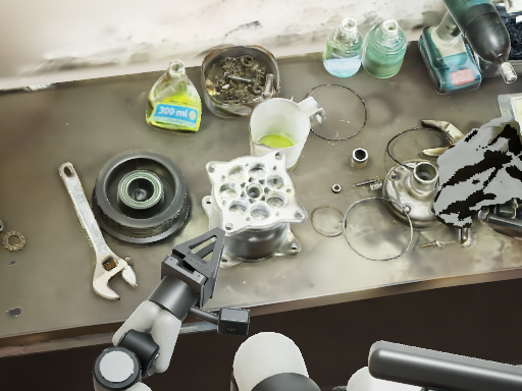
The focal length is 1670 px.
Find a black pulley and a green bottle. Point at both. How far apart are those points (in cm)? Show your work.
Black pulley: pixel (120, 201), depth: about 243.2 cm
Green bottle: pixel (345, 56), depth: about 257.2 cm
Difference in the image plane: about 40.1 cm
Depth difference = 257.2 - 243.2 = 14.0 cm
Distance = sqrt(difference in the image plane^2 + depth difference^2) = sqrt(40.1^2 + 14.0^2) = 42.5 cm
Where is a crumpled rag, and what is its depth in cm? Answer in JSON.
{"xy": [457, 200], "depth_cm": 246.4}
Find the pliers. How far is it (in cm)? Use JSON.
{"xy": [448, 128], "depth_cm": 257.3}
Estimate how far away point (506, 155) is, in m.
2.498
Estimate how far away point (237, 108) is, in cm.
253.7
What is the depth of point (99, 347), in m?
3.031
